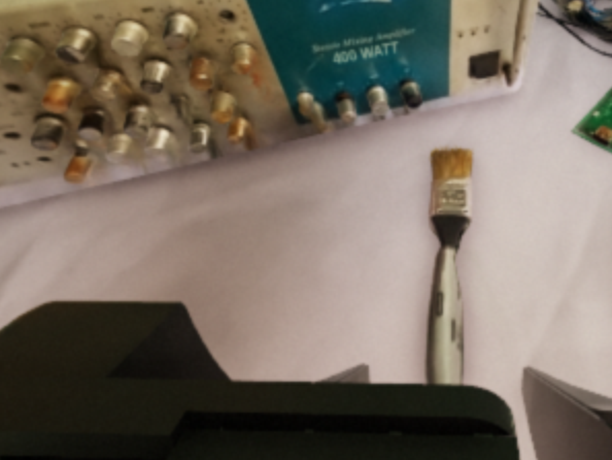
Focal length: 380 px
> Estimate the camera's range to the paint brush at 454,190.
Close to 25.7 cm.
> What is the true 3D distance from the paint brush at 454,190 to the spot at 240,450?
Estimated: 24.7 cm.
> closest to cam between the spot at 254,5 and the spot at 147,351?
the spot at 147,351
> Camera-to-spot at 433,357 range?
Estimated at 21.5 cm.
> Identify the one closer to the camera: the spot at 573,405 or the spot at 308,126.
Should be the spot at 573,405.
